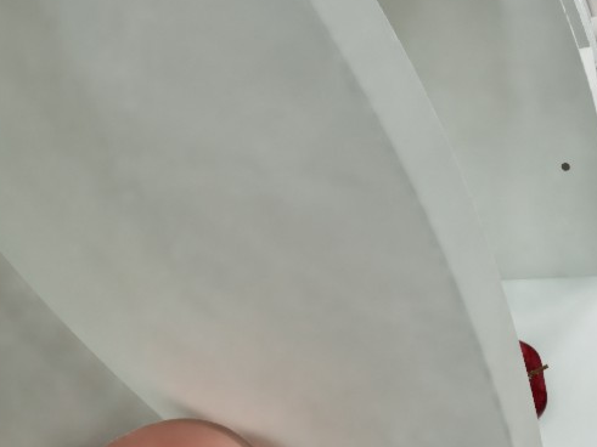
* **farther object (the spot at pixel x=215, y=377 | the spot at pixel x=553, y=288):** the spot at pixel x=553, y=288
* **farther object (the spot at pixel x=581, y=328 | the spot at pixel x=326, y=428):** the spot at pixel x=581, y=328
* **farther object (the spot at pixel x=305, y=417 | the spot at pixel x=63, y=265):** the spot at pixel x=63, y=265
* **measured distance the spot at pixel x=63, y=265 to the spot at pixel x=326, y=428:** 8.6 cm
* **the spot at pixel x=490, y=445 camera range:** 5.9 cm
